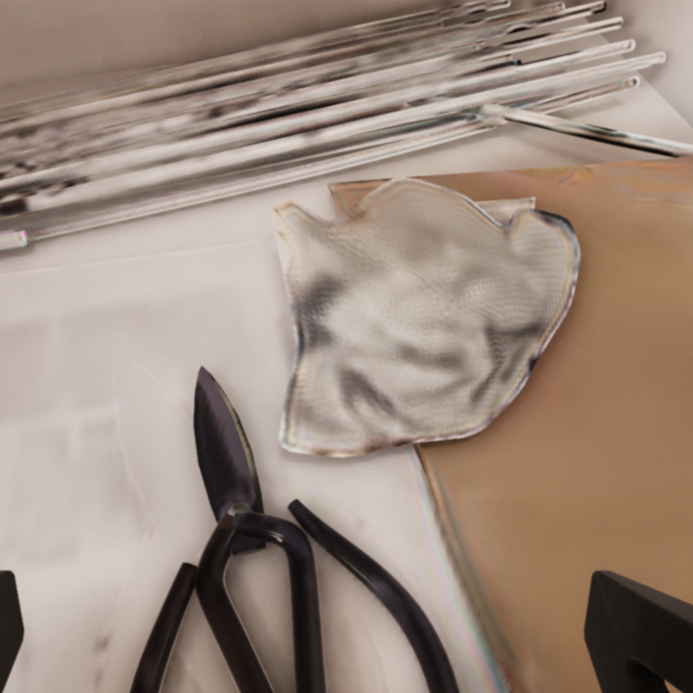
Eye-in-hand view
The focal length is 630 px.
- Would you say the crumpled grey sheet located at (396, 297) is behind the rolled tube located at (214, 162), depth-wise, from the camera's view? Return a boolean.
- false
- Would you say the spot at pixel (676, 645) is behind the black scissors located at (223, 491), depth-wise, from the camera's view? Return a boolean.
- false
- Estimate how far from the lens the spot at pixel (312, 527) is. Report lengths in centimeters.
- 19.2 centimeters
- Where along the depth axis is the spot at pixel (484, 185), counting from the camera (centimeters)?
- 29.2 centimeters
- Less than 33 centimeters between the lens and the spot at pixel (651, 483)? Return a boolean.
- true
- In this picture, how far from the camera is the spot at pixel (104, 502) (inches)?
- 8.1 inches
